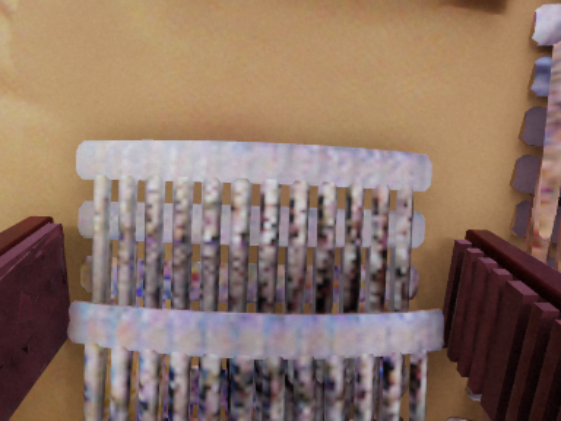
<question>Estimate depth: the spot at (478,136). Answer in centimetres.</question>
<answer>Approx. 9 cm.</answer>
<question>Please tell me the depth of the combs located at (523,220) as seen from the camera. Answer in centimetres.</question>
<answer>Approx. 9 cm.</answer>
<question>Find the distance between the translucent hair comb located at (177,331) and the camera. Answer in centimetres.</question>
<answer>Approx. 7 cm.</answer>
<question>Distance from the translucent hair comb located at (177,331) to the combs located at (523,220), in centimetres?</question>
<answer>Approx. 7 cm.</answer>
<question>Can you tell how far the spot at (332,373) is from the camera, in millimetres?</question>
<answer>Approx. 73 mm.</answer>
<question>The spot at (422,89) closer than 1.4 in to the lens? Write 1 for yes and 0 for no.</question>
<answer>0</answer>
